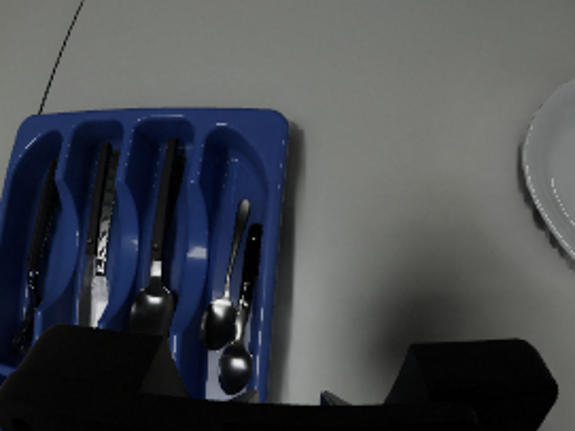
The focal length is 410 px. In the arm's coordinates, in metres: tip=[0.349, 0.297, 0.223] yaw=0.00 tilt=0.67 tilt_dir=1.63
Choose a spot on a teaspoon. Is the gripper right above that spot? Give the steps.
Teaspoon: pixel (234, 357)
Where the gripper would land: (302, 353)
Gap right in the picture ~ -0.058 m
Gap up in the picture ~ -0.006 m
Picture right, in the arm's axes = (cos(yaw), sin(yaw)) = (cos(0.00), sin(0.00)) = (1.000, 0.000)
Picture up, in the arm's axes = (-sin(yaw), cos(yaw)) = (0.000, 1.000)
Move = gap right * picture right + gap up * picture up = -0.058 * (1.000, 0.000) + (-0.006) * (0.000, 1.000) = (-0.058, -0.006) m
Target = tip + move = (0.349, 0.297) + (-0.058, -0.006) = (0.291, 0.291) m
Distance to move = sqrt((-0.058)**2 + (-0.006)**2) = 0.058 m
Lined up (within 0.02 m)? 0.058 >= 0.02, so no
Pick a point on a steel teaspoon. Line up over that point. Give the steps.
Steel teaspoon: pixel (221, 321)
Where the gripper would land: (302, 353)
Gap right in the picture ~ -0.070 m
Gap up in the picture ~ 0.024 m
Picture right, in the arm's axes = (cos(yaw), sin(yaw)) = (cos(0.00), sin(0.00)) = (1.000, 0.000)
Picture up, in the arm's axes = (-sin(yaw), cos(yaw)) = (0.000, 1.000)
Move = gap right * picture right + gap up * picture up = -0.070 * (1.000, 0.000) + 0.024 * (0.000, 1.000) = (-0.070, 0.024) m
Target = tip + move = (0.349, 0.297) + (-0.070, 0.024) = (0.279, 0.321) m
Distance to move = sqrt((-0.070)**2 + 0.024**2) = 0.074 m
Lined up before moving (within 0.02 m)? 0.074 >= 0.02, so no
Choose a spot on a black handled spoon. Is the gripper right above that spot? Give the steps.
Black handled spoon: pixel (158, 313)
Where the gripper would land: (302, 353)
Gap right in the picture ~ -0.126 m
Gap up in the picture ~ 0.028 m
Picture right, in the arm's axes = (cos(yaw), sin(yaw)) = (cos(0.00), sin(0.00)) = (1.000, 0.000)
Picture up, in the arm's axes = (-sin(yaw), cos(yaw)) = (0.000, 1.000)
Move = gap right * picture right + gap up * picture up = -0.126 * (1.000, 0.000) + 0.028 * (0.000, 1.000) = (-0.126, 0.028) m
Target = tip + move = (0.349, 0.297) + (-0.126, 0.028) = (0.223, 0.325) m
Distance to move = sqrt((-0.126)**2 + 0.028**2) = 0.129 m
Lined up (within 0.02 m)? 0.129 >= 0.02, so no
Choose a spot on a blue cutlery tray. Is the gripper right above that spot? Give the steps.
Blue cutlery tray: pixel (242, 158)
Where the gripper would land: (302, 353)
Gap right in the picture ~ -0.059 m
Gap up in the picture ~ 0.172 m
Picture right, in the arm's axes = (cos(yaw), sin(yaw)) = (cos(0.00), sin(0.00)) = (1.000, 0.000)
Picture up, in the arm's axes = (-sin(yaw), cos(yaw)) = (0.000, 1.000)
Move = gap right * picture right + gap up * picture up = -0.059 * (1.000, 0.000) + 0.172 * (0.000, 1.000) = (-0.059, 0.172) m
Target = tip + move = (0.349, 0.297) + (-0.059, 0.172) = (0.290, 0.469) m
Distance to move = sqrt((-0.059)**2 + 0.172**2) = 0.182 m
Lined up (within 0.02 m)? 0.182 >= 0.02, so no
